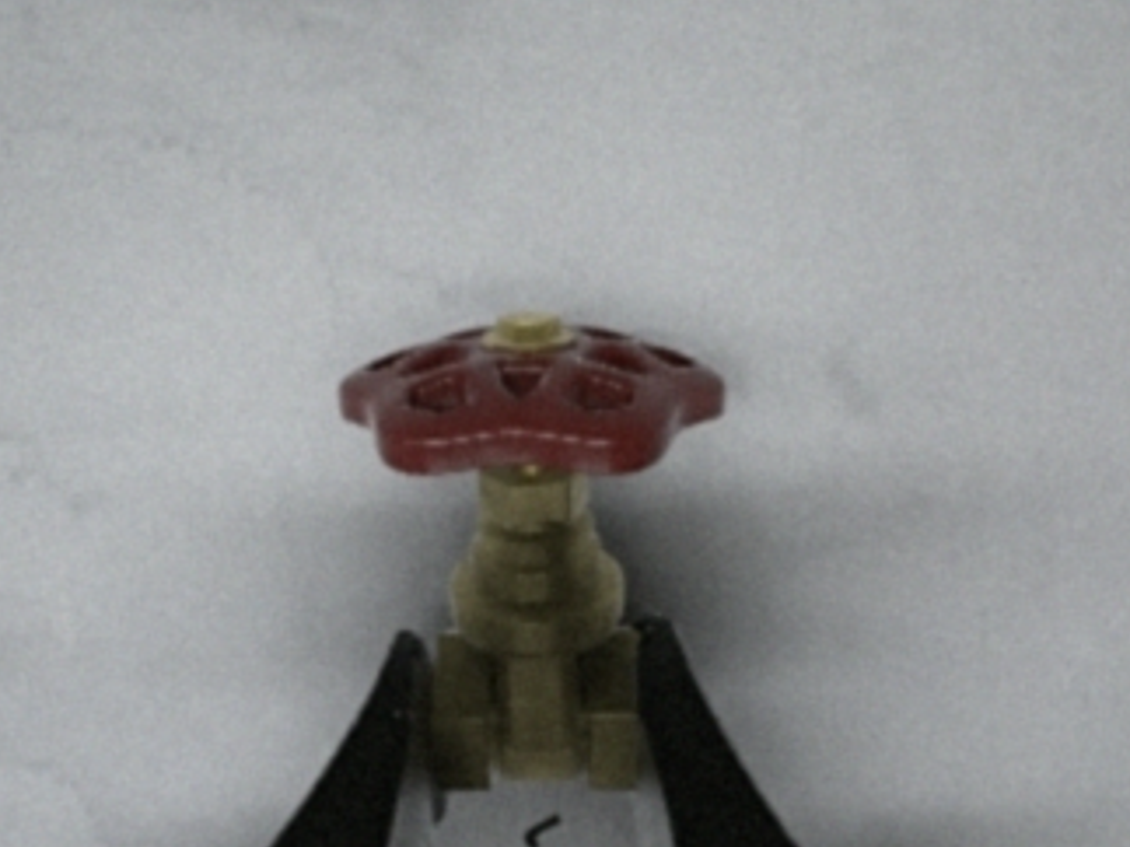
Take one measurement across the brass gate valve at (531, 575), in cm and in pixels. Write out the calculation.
Actual size ~ 6.9 cm
Edges: (531, 311), (531, 784)
Apparent size = 784 - 311 = 473 px
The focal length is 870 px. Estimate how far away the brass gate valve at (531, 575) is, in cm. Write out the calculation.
Distance = focal length * actual size / apparent size = 870 * 6.9 / 473 = 12.7 cm
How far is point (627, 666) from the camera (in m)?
0.129
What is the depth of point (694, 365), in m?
0.117
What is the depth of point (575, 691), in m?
0.124
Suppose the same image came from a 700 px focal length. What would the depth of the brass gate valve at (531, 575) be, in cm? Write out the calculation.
Distance = focal length * actual size / apparent size = 700 * 6.9 / 473 = 10.2 cm
